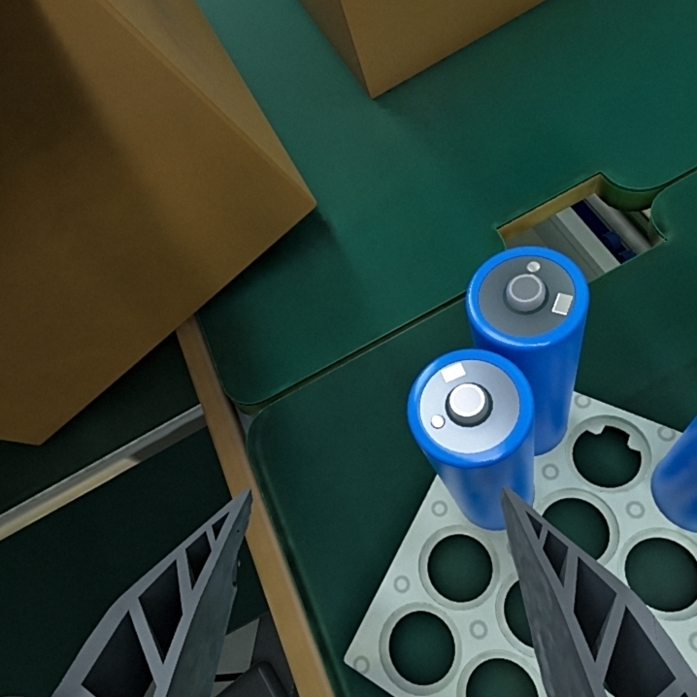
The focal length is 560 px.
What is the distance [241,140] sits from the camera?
32.0cm

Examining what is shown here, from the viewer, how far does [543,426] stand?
248 millimetres

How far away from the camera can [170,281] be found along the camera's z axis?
0.375m

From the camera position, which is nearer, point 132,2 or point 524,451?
point 524,451

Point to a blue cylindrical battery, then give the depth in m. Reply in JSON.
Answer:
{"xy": [481, 448], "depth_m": 0.168}

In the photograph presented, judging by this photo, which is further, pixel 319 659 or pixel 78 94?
pixel 319 659

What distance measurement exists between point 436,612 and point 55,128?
29.6cm

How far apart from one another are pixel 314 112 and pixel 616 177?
0.248 metres

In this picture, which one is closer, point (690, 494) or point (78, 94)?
point (690, 494)

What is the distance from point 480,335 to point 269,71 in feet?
1.408

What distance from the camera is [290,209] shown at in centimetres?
37.1

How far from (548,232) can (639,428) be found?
2.128ft

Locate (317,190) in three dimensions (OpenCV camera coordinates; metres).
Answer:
(-0.023, -0.120, 0.440)

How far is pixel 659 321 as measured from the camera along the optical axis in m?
0.317

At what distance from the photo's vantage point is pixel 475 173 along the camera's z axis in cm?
40.2

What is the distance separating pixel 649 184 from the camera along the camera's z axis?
0.356 m

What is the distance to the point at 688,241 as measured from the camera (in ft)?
1.093

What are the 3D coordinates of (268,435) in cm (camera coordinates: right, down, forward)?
(-5.0, 5.6, 35.9)
